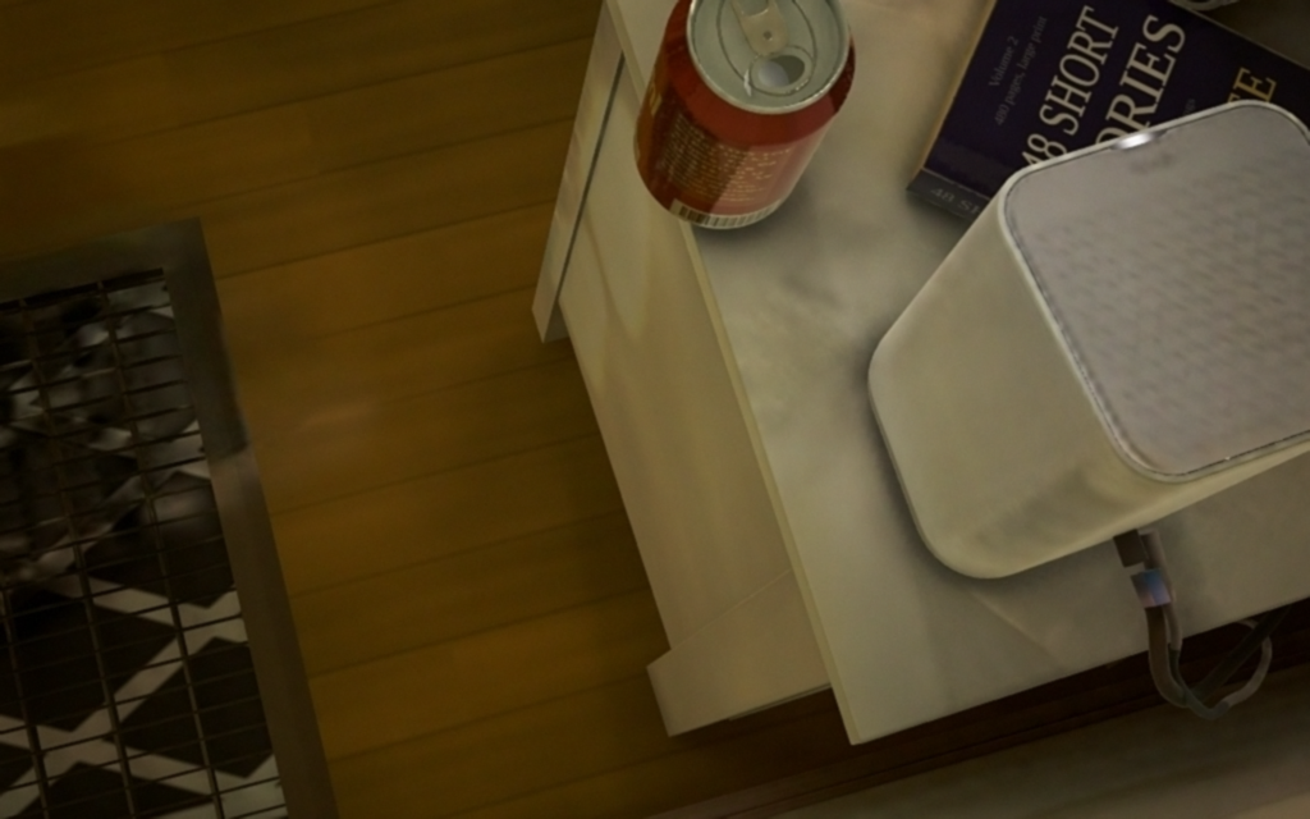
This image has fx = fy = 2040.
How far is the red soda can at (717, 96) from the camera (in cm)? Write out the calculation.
Real span ≈ 6.4 cm
Opposite edges: (651, 76), (827, 131)
Apparent span = √((827 − 651)² + (131 − 76)²) = 184 px
Depth = focal length × real span / apparent span = 2040 × 6.4 / 184 = 71.0 cm
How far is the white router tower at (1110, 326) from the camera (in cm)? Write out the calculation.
Real span ≈ 11.4 cm
Opposite edges: (1051, 158), (1176, 510)
Apparent span = √((1176 − 1051)² + (510 − 158)²) = 374 px
Depth = focal length × real span / apparent span = 2040 × 11.4 / 374 = 62.2 cm
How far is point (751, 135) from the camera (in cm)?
66.9
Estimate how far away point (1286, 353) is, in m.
0.573
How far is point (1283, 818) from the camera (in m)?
0.587
